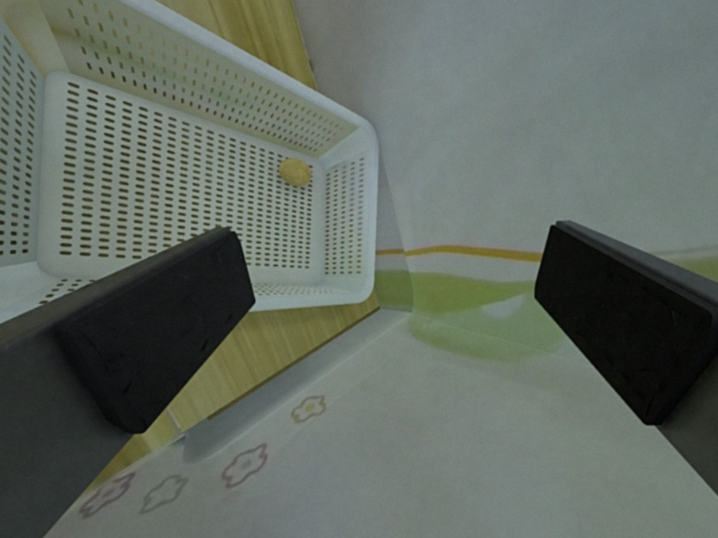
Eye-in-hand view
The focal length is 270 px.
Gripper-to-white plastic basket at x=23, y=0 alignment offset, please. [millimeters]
left by 278 millimetres, up by 127 millimetres
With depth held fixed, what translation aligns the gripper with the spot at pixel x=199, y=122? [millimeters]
left by 236 millimetres, up by 52 millimetres
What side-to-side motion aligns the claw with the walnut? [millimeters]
left by 148 millimetres
